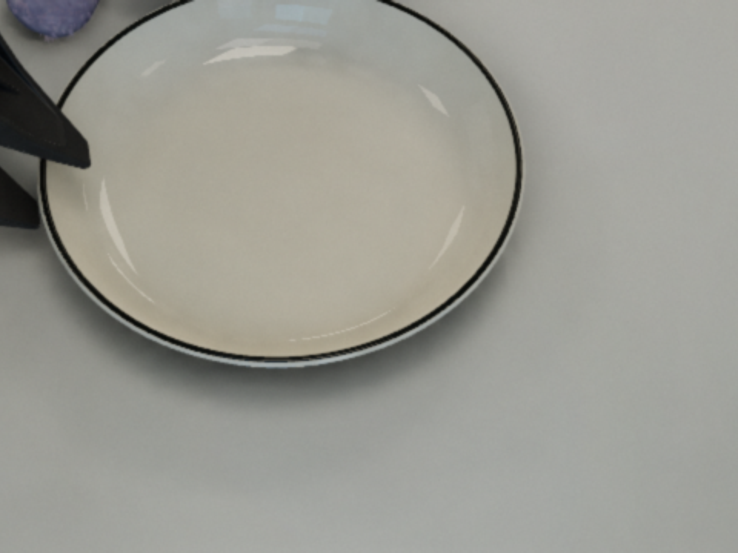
What distance is the white plate at [216, 241] from the camera at? About 75.4 centimeters.
Find out if the spot at [326, 441] is farther than 100 centimeters from the camera No.
How far is the spot at [131, 281] from where the picture was taken? About 74.1 centimeters.
Find the distance between the spot at [312, 37] and the camera. About 80.4 centimeters.
Say the depth of the spot at [391, 223]. About 75.9 centimeters.
Give me the range from the camera to the spot at [62, 111]. About 76.3 centimeters.
Report the depth value at the spot at [53, 264]. About 76.1 centimeters.
The spot at [222, 515] is how far from the camera? About 70.0 centimeters.
